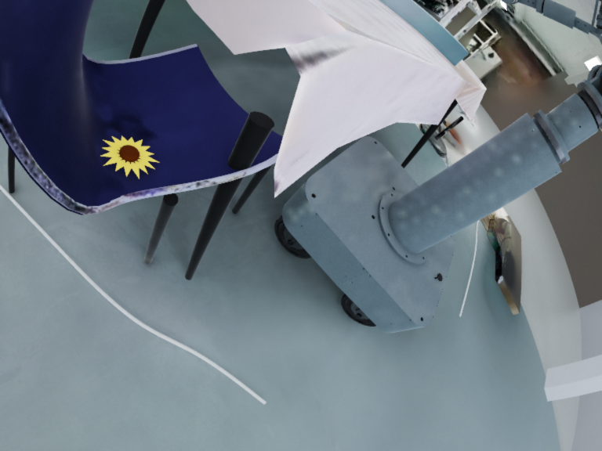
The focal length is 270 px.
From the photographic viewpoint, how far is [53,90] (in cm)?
19.0

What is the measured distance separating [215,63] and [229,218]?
37.44 inches

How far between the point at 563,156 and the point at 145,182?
80.8 cm

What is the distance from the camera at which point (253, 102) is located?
1244 mm

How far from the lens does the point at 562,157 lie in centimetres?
38.0

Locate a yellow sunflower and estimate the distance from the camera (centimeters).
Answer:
(133,153), 34.8 centimeters

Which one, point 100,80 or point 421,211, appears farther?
point 421,211

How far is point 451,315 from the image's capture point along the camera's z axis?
1.320m

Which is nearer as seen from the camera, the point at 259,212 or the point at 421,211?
the point at 421,211

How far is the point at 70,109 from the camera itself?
23.7 cm

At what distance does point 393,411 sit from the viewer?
0.902m

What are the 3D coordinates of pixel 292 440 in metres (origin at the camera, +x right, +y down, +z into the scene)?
(-0.027, 0.706, 0.692)

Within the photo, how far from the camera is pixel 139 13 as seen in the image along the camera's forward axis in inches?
45.40

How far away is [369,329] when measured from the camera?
1.021 metres

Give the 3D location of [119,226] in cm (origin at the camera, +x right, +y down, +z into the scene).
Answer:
(-57.5, 0.4, 72.5)

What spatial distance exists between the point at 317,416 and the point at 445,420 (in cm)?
80.7

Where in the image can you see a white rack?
(447,17)

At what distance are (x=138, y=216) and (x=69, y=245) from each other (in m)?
0.256

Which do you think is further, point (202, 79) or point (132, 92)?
point (202, 79)
